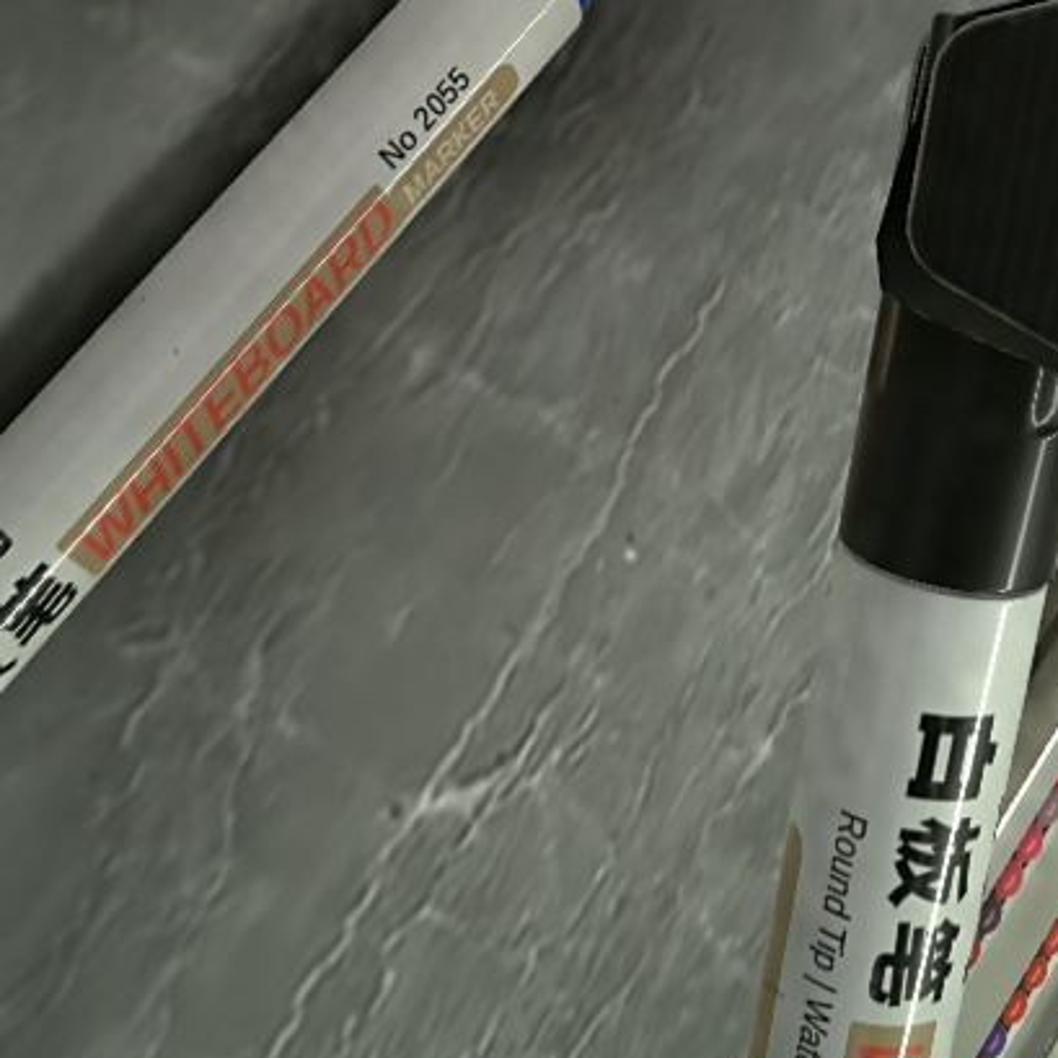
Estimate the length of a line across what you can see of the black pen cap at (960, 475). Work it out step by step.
Actual size ≈ 1.5 cm
Endpoints: (940, 586), (984, 344)
Size in the image = √((984 - 940)² + (586 - 344)²) = 246 px
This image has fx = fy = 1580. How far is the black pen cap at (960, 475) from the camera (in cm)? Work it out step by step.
Distance from the camera = focal length × actual size / size in the image = 1580 × 1.5 / 246 = 9.6 cm
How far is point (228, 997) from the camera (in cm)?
16.9
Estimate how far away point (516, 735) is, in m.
0.189
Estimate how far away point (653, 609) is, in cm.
20.1
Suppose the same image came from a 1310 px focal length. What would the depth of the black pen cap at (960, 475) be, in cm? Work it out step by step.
Distance from the camera = focal length × actual size / size in the image = 1310 × 1.5 / 246 = 8.0 cm
